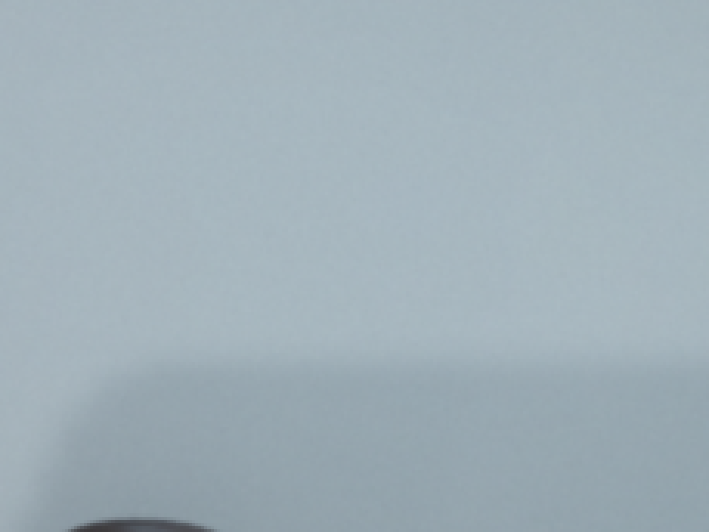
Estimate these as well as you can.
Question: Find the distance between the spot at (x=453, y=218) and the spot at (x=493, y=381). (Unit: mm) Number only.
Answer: 18

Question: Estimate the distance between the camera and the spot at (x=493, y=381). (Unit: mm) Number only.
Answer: 161

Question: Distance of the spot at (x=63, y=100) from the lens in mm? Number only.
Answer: 170

